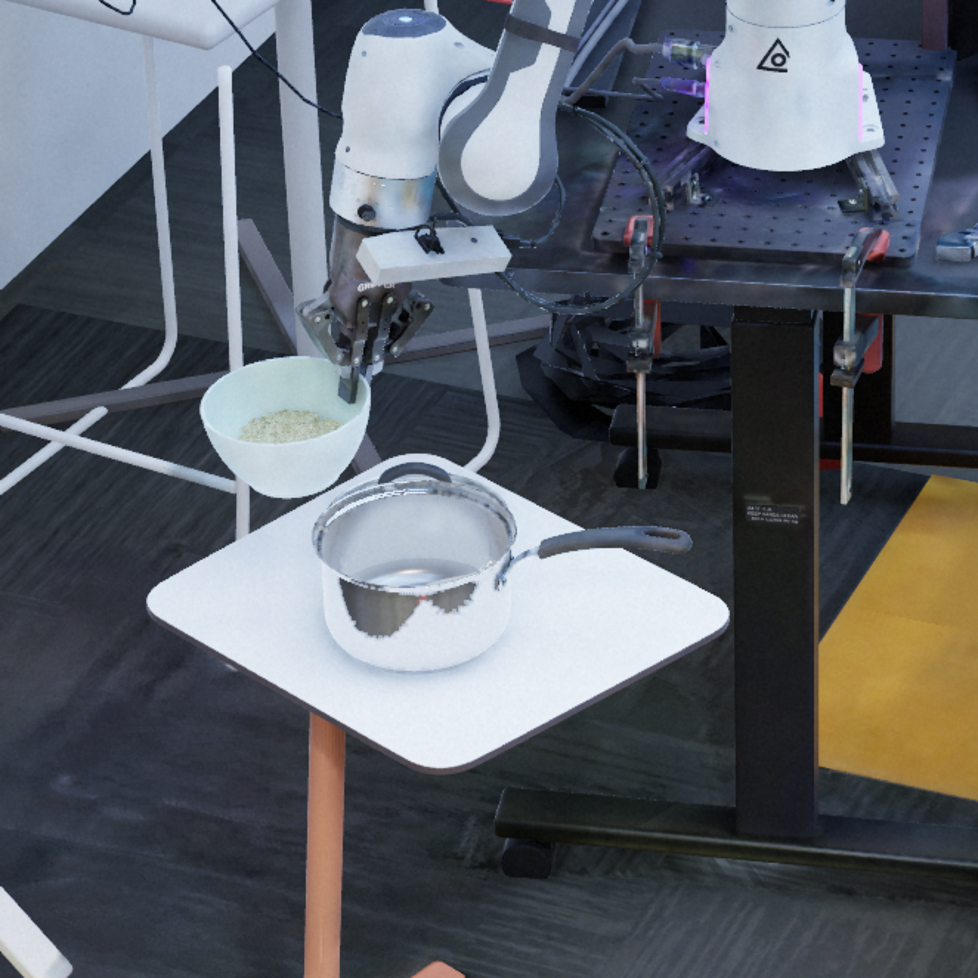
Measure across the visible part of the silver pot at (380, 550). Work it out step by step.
Physical span ≈ 30.5 cm
Edge pixels: (323, 593), (676, 530)
Span in the image = √((676 - 323)² + (593 - 530)²) = 359 px
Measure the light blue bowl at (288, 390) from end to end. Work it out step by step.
Physical span ≈ 14.1 cm
Edge pixels: (203, 426), (366, 426)
Span in the image = 366 - 203 = 163 px
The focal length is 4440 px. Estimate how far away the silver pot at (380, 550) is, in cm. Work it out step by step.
Distance from the camera = focal length × physical span / span in the image = 4440 × 30.5 / 359 = 377.2 cm
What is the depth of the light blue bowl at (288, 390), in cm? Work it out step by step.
Distance from the camera = focal length × physical span / span in the image = 4440 × 14.1 / 163 = 384.1 cm
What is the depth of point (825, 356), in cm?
508.4
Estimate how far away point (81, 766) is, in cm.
477.5
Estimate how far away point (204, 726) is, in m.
4.832
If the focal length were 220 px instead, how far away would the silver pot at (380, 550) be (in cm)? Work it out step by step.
Distance from the camera = focal length × physical span / span in the image = 220 × 30.5 / 359 = 18.7 cm
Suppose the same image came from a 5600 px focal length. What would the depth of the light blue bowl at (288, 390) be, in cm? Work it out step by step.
Distance from the camera = focal length × physical span / span in the image = 5600 × 14.1 / 163 = 484.4 cm
